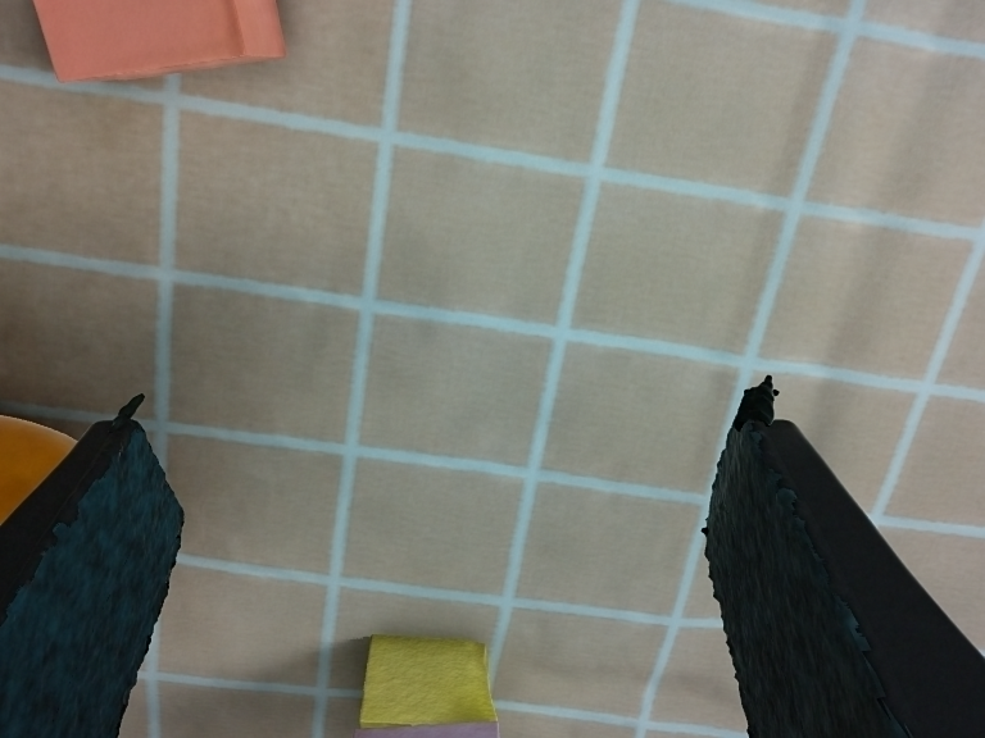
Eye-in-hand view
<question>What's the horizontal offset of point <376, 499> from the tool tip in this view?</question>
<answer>left: 2.5 cm</answer>
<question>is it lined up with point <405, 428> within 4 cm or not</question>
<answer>no</answer>
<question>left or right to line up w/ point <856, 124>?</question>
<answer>right</answer>
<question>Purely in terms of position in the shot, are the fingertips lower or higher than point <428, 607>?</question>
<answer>higher</answer>
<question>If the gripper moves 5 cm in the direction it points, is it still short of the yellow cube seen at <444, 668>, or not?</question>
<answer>no</answer>
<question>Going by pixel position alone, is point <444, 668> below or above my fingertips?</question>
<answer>below</answer>
